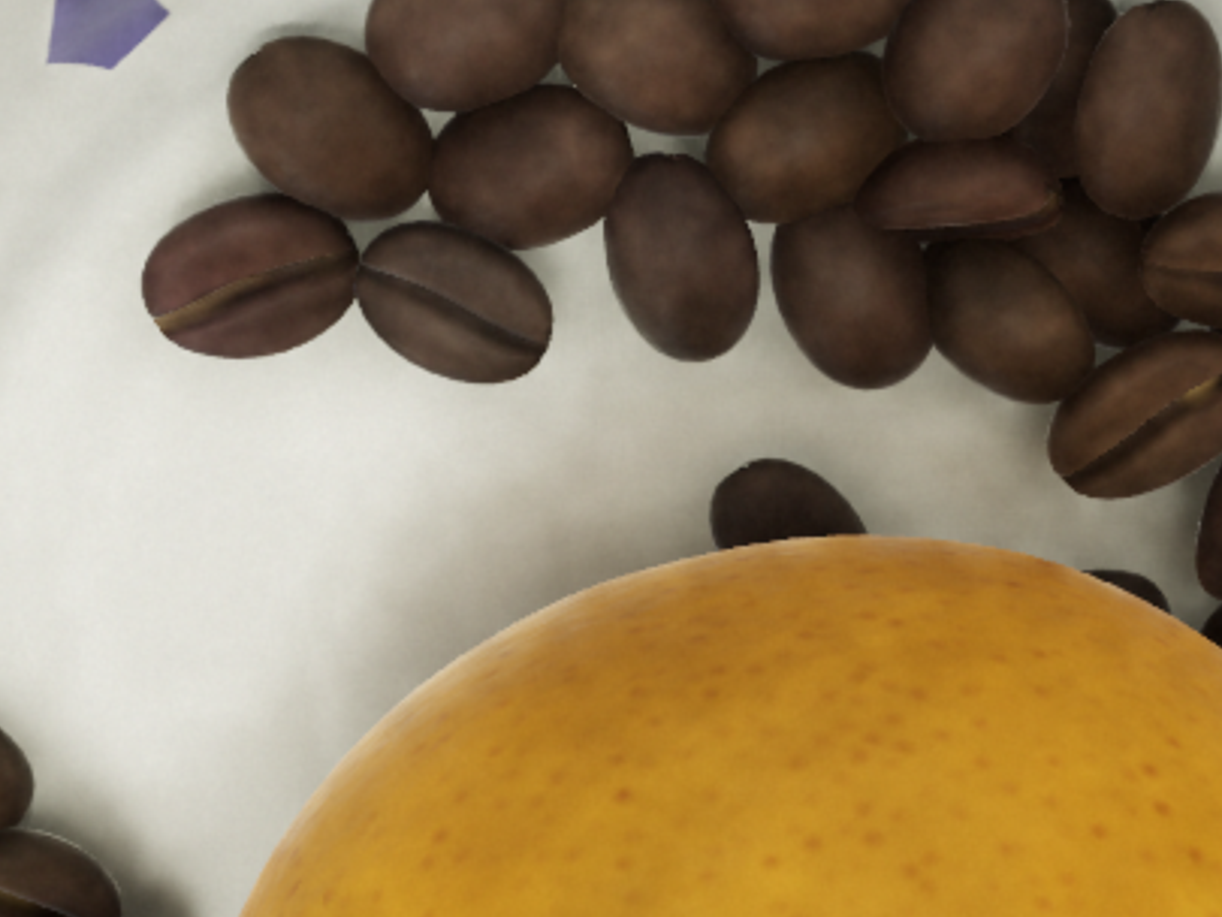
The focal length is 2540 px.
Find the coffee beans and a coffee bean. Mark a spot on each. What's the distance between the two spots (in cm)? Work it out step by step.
Coffee beans: at (1072, 125), depth ≈ 12.8 cm
Coffee bean: at (849, 279), depth ≈ 13.2 cm
Difference across the image ≈ 1.3 cm
Depth difference = 13.2 - 12.8 = 0.4 cm
Straight-line distance = sqrt(difference across the image^2 + depth difference^2) = sqrt(1.3^2 + 0.4^2) = 1.4 cm
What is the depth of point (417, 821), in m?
0.105
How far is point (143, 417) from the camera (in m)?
0.142
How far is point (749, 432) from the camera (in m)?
0.141
